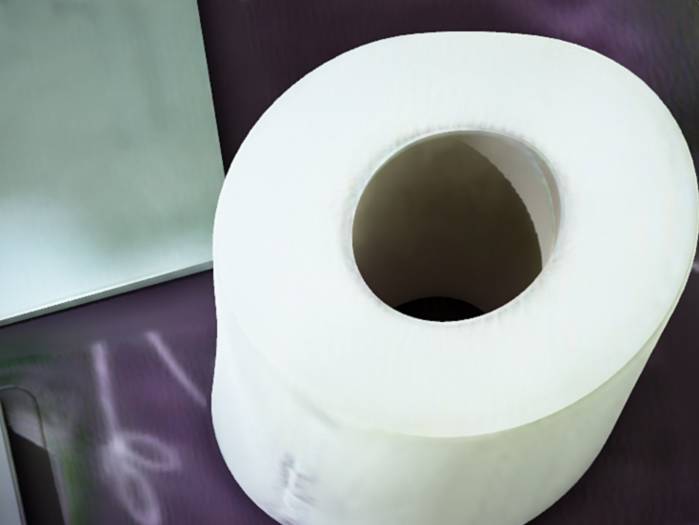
Q: From the camera, how far is the white paper roll at [459, 144]? [inches] Leave out the unit.
A: 20.0
Q: So how far away from us is point [162, 466] in this picture? [inches] Leave out the unit.
A: 22.9
Q: Is point [61, 31] more distant from the camera than 20 inches?
A: yes
Q: What depth does the camera see point [109, 54] at? [inches] Leave out the unit.
A: 23.8
Q: Quick one: depth of point [216, 475]? [inches] Leave out the unit.
A: 22.9
